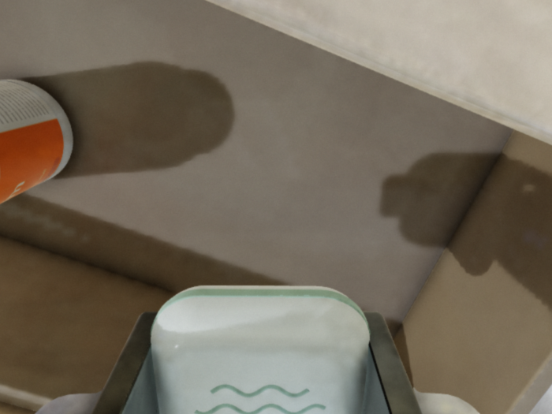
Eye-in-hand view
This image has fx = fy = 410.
Depth of pixel <222, 389> from the viewer?
a: 6.2 cm
b: 9.2 cm
c: 13.7 cm
d: 20.6 cm
Answer: b
How far off is pixel <13, 315> from whoever took this picture?
a: 29.9 cm
b: 51.8 cm
c: 17.3 cm
Answer: c
For this image, is pixel <262, 319> less than 6 cm away from the camera?
a: No
b: Yes
Answer: a
What's the spatial distance between pixel <262, 319> and pixel <131, 235>?
a: 4.8 cm
b: 15.0 cm
c: 2.7 cm
d: 8.5 cm
Answer: b
